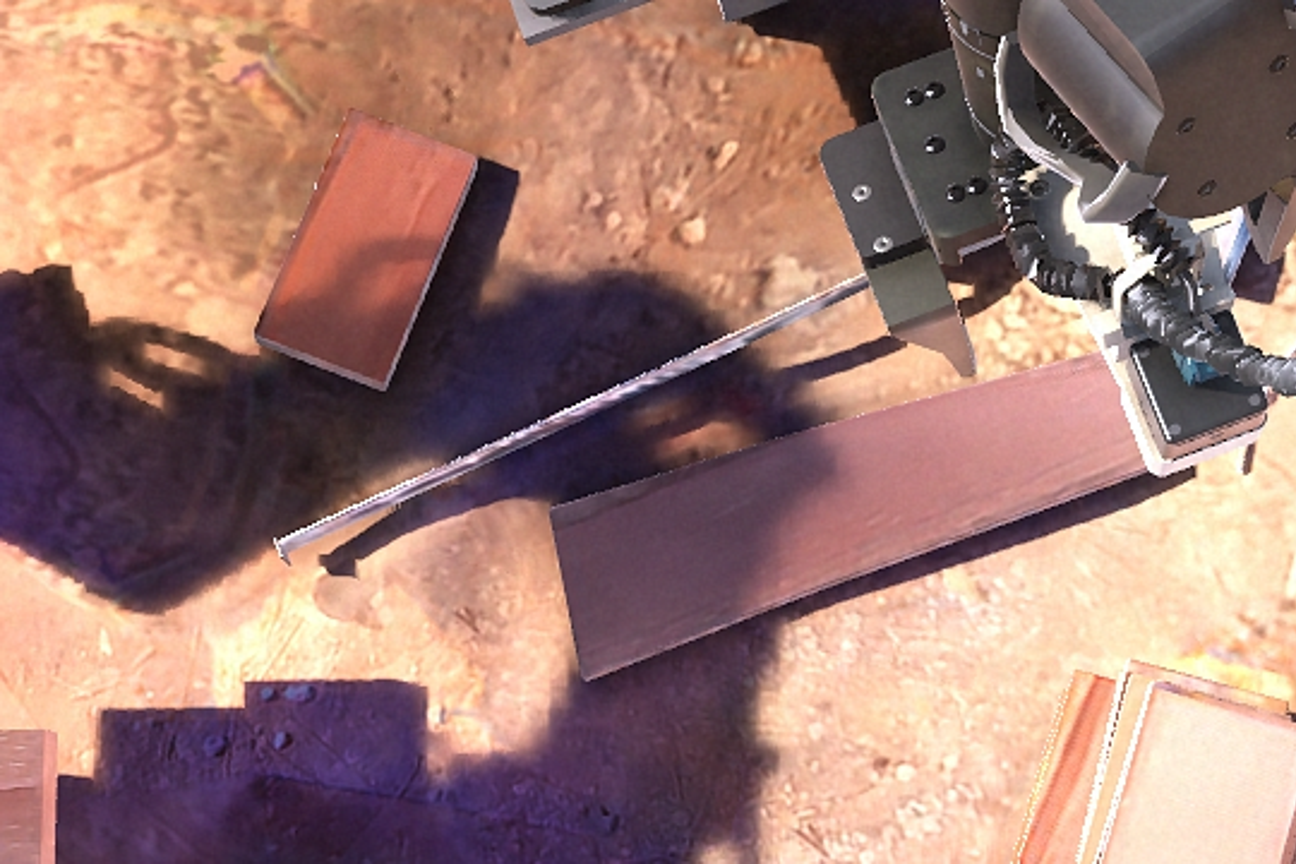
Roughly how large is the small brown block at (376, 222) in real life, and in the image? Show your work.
Actual size ≈ 11.6 cm
Edge pixels: (317, 366), (414, 132)
Size in pixels = √((414 - 317)² + (366 - 132)²) = 253 px
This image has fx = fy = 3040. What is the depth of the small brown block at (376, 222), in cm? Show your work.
Depth = focal length × actual size / size in pixels = 3040 × 11.6 / 253 = 139.4 cm
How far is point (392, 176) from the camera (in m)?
1.36
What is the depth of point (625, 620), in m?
1.33
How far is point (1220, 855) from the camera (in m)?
1.14
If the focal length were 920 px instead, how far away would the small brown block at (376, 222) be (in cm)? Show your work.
Depth = focal length × actual size / size in pixels = 920 × 11.6 / 253 = 42.2 cm
